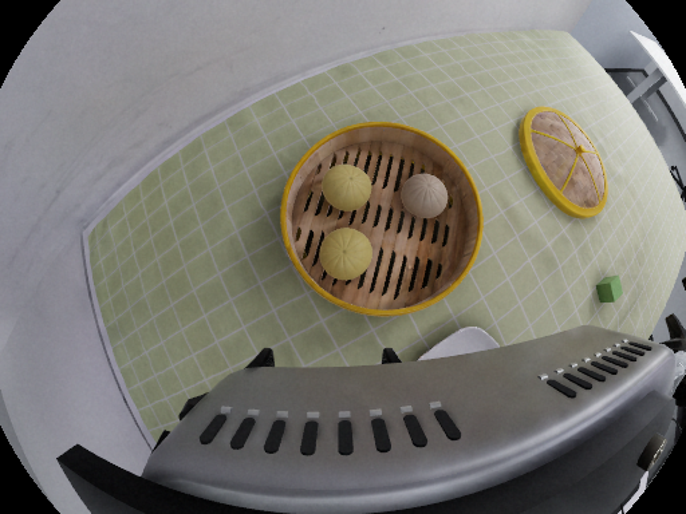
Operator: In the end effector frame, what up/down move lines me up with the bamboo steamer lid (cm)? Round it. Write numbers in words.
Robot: Up sixteen centimetres
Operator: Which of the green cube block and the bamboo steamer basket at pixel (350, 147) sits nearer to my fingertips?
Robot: The bamboo steamer basket
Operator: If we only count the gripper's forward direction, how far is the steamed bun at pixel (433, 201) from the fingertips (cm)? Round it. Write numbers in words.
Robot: Fourteen centimetres
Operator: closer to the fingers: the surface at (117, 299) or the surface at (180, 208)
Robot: The surface at (180, 208)
